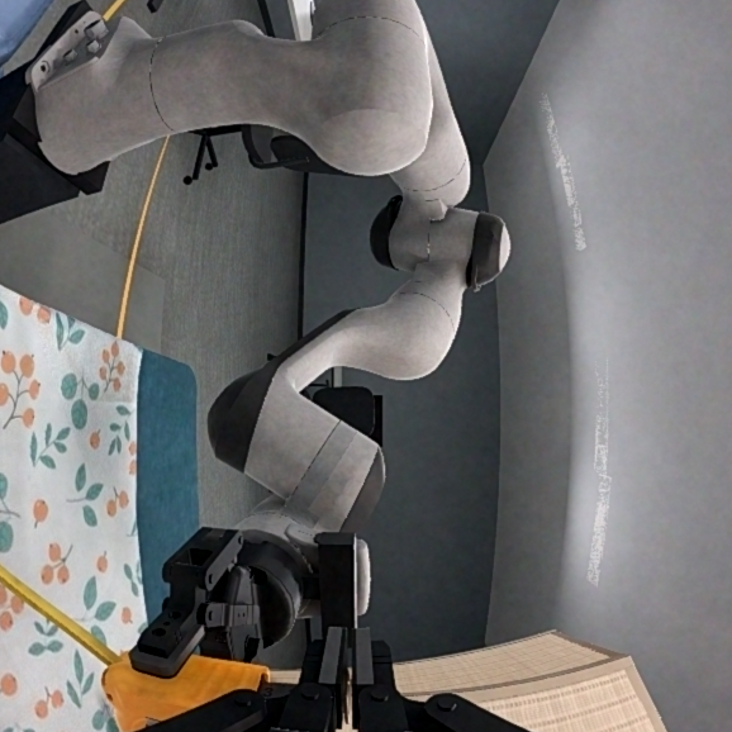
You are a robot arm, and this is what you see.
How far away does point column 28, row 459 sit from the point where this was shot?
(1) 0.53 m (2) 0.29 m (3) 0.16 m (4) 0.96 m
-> (2)
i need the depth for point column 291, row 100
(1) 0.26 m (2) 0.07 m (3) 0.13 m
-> (1)
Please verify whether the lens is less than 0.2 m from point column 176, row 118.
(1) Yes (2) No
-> (2)
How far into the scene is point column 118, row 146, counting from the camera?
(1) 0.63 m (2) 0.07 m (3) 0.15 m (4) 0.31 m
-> (4)
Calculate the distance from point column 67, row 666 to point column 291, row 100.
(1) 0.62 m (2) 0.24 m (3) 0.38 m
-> (1)
